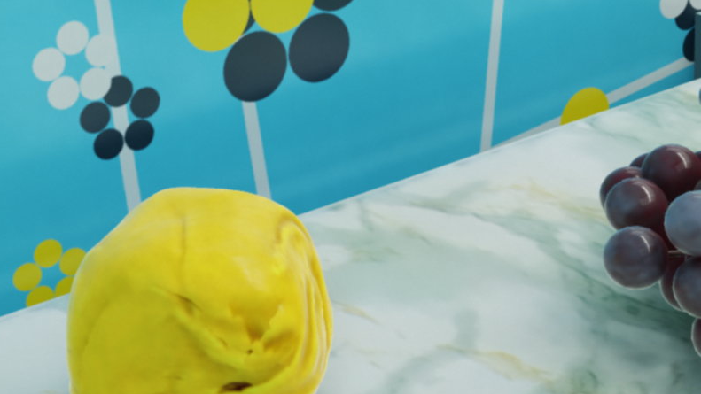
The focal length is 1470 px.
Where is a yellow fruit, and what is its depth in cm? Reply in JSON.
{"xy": [215, 306], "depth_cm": 36.7}
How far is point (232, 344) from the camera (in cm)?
37.0
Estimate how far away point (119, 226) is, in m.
0.403
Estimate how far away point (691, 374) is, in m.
0.426
